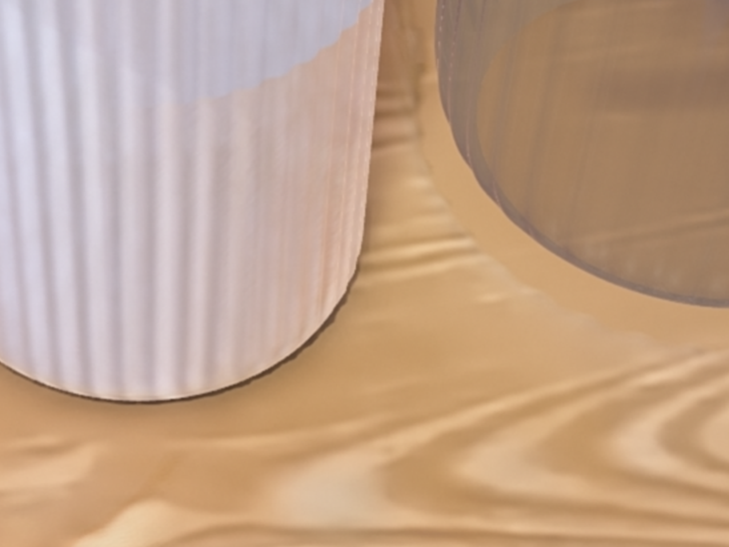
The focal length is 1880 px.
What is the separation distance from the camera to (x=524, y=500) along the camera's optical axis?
0.379 metres

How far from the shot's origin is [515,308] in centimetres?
41.0

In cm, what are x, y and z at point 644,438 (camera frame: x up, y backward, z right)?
(-3.3, -39.1, 5.7)

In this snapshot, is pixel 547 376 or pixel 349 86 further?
pixel 547 376

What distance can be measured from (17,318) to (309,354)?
6.4 centimetres

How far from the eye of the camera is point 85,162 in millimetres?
329

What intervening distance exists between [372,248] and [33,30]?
5.13 inches

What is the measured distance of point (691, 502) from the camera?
382mm

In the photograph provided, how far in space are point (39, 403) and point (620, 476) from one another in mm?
118

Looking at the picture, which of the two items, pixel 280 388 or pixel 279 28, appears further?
pixel 280 388

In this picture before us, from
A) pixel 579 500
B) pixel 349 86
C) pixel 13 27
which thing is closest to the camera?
pixel 13 27

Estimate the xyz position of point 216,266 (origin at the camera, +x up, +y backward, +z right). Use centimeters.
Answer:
(0.1, -35.5, -2.8)

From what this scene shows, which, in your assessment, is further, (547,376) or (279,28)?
(547,376)

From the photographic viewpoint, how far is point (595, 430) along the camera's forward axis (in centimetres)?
39.2

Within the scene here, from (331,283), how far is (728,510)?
0.090 m

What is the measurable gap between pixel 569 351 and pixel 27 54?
14.6 centimetres

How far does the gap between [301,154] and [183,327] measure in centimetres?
4.5

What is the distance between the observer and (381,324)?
40.5 cm

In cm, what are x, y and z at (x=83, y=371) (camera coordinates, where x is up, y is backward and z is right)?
(-2.0, -37.6, -5.6)

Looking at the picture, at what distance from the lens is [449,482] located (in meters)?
0.381

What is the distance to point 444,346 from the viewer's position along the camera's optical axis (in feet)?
1.320

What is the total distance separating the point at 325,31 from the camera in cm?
32.8

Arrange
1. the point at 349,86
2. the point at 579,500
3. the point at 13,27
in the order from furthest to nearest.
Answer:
1. the point at 579,500
2. the point at 349,86
3. the point at 13,27
